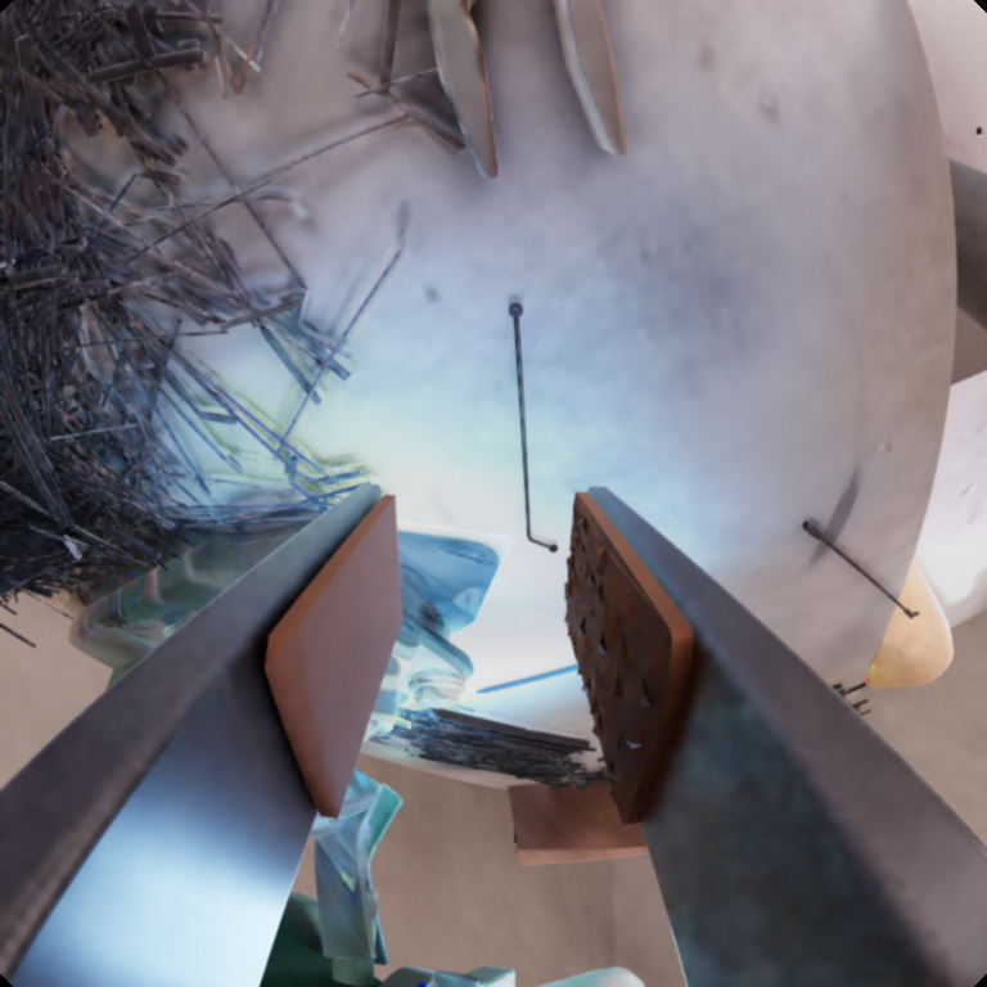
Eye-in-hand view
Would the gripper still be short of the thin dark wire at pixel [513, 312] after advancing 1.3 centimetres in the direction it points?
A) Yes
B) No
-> A)
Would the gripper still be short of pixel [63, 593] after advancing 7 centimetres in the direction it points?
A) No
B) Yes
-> B)
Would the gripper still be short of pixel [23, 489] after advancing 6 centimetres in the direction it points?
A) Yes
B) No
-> B)
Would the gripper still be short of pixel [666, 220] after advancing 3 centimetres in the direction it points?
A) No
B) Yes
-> A)
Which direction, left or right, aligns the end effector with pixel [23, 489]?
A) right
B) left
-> B)
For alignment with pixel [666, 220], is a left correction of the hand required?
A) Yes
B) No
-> B)
